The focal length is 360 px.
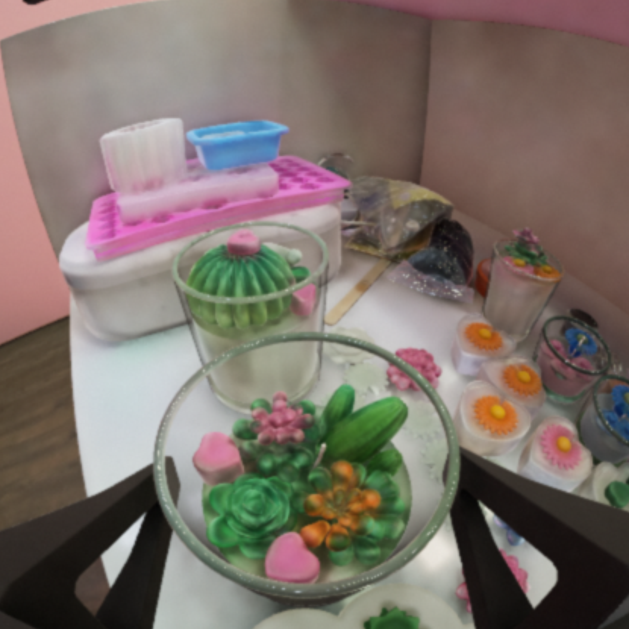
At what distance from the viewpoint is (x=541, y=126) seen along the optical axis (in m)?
0.302

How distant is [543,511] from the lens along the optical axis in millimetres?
54

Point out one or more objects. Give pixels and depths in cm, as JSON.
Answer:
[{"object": "white oval box", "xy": [147, 302], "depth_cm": 23.9}, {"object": "white ribbed cylindrical mold", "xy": [155, 155], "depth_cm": 21.8}, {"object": "clear plastic pouch", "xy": [402, 225], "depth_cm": 33.2}, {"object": "wooden stir stick", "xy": [378, 270], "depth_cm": 32.5}]

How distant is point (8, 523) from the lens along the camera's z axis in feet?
2.281

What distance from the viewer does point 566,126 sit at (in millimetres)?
277

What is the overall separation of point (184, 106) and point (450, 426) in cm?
33.3

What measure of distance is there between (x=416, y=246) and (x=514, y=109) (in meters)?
0.212

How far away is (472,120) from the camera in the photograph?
377 mm

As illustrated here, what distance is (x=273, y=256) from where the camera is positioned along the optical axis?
0.172 m

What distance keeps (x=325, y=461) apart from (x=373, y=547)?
0.036 meters

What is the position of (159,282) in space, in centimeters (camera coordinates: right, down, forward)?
(-10.8, -2.3, 23.6)

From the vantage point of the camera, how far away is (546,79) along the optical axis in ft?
0.885

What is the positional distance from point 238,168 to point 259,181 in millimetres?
34

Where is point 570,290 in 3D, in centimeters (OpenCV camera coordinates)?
(27.1, -2.7, 31.4)

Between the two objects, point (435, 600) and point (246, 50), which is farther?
point (246, 50)

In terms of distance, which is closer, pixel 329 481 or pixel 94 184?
pixel 329 481

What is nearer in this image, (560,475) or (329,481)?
(329,481)

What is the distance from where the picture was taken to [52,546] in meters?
0.043
